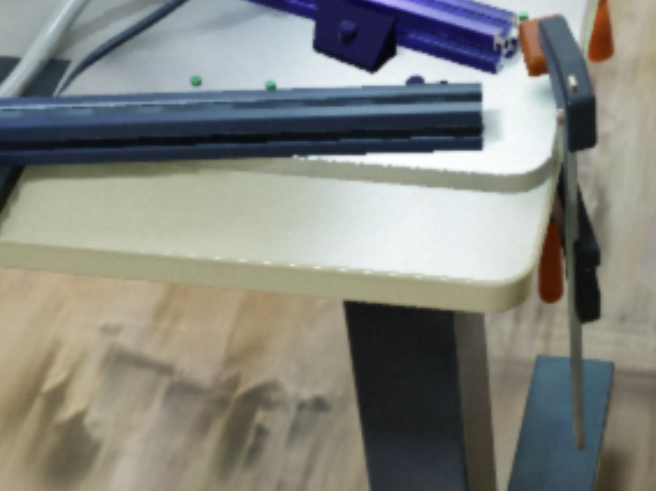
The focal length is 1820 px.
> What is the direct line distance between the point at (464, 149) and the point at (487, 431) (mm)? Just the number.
286
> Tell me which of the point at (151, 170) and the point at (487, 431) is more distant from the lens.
point at (487, 431)
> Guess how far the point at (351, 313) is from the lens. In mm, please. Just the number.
992
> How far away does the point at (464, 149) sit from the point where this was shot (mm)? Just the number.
894
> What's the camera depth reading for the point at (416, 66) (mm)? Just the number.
952
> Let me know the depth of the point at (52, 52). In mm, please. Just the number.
986
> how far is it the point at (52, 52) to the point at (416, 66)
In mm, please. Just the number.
196
